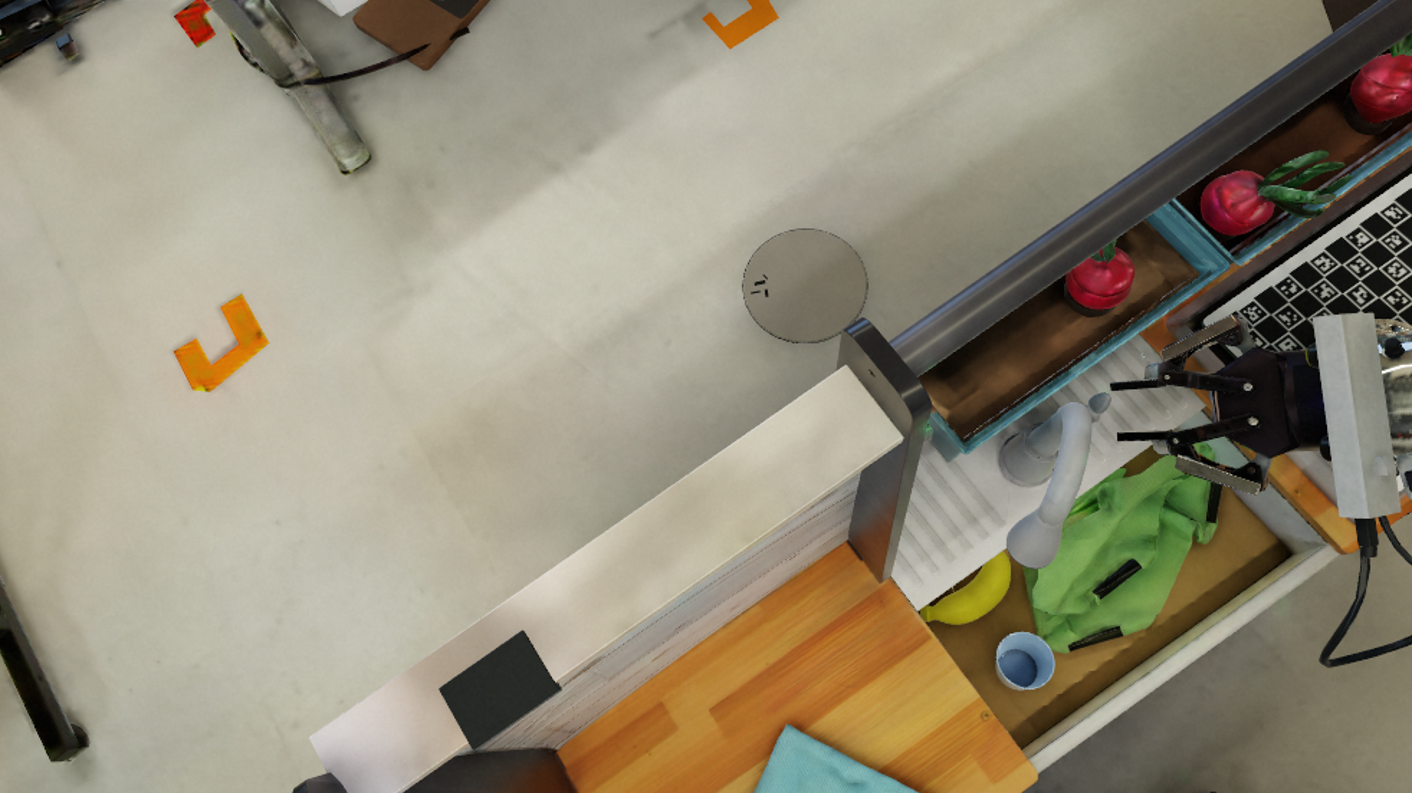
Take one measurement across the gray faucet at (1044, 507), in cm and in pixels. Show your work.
True span ≈ 13.0 cm
Opposite edges: (1031, 568), (1068, 404)
Span in the image = √((1068 - 1031)² + (568 - 404)²) = 168 px
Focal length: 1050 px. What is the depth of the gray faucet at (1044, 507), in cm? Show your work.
Depth = focal length · true span / span in the image = 1050 · 13.0 / 168 = 81.2 cm
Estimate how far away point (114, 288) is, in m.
1.871
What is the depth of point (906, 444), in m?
0.533
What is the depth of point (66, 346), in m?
1.846
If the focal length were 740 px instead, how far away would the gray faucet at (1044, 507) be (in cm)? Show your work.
Depth = focal length · true span / span in the image = 740 · 13.0 / 168 = 57.3 cm
